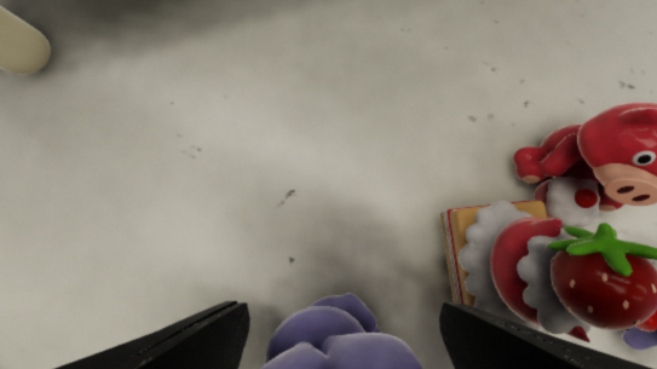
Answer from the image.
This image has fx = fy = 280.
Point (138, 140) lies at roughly 14.0 cm from the camera.
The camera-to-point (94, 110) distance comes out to 14.3 cm.
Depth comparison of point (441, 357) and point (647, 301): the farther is point (441, 357).
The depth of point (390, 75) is 14.3 cm.
